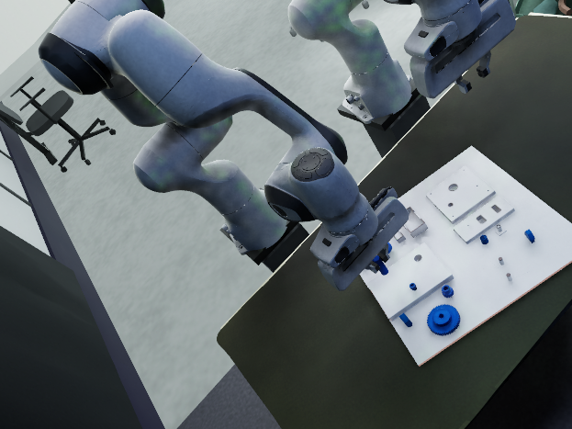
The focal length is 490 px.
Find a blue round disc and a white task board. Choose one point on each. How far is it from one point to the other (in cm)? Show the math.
Blue round disc: at (443, 324), depth ≈ 90.2 cm
White task board: at (438, 242), depth ≈ 103.1 cm
Offset in the image plane ≈ 15.4 cm
Depth offset = 103.1 - 90.2 = 12.9 cm
Straight-line distance = √(offset in the image plane² + depth offset²) = √(15.4² + 12.9²) = 20.1 cm
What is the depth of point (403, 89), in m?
1.312
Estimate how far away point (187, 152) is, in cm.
103.9
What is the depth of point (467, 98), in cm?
124.7
